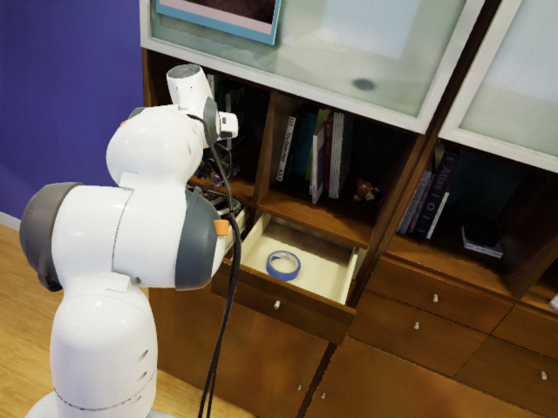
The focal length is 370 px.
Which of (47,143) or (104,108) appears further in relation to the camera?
(47,143)

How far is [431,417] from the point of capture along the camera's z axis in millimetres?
1255

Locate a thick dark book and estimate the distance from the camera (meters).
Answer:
(424, 224), 1.056 meters

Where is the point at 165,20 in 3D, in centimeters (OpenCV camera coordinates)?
(-26.3, -43.6, 85.3)

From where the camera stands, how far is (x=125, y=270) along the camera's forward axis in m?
0.389

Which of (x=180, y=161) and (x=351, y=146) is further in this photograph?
(x=351, y=146)

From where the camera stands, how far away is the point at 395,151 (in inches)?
47.80

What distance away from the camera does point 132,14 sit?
1302 millimetres

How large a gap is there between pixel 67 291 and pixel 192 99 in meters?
0.466

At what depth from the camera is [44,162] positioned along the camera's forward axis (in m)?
1.867

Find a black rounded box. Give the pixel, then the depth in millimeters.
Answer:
(477, 224), 1065 millimeters

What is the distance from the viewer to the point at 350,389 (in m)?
1.323

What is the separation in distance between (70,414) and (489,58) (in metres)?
0.836

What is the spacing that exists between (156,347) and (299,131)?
0.800 meters

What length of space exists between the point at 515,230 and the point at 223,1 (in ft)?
3.200

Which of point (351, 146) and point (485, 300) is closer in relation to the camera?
point (485, 300)

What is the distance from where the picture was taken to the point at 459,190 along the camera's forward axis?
121.0cm

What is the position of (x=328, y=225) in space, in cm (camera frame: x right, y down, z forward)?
(13.9, 4.8, 103.9)

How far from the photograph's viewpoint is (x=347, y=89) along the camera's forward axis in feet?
2.615

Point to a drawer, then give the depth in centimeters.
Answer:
[538, 325], 93.8 centimeters
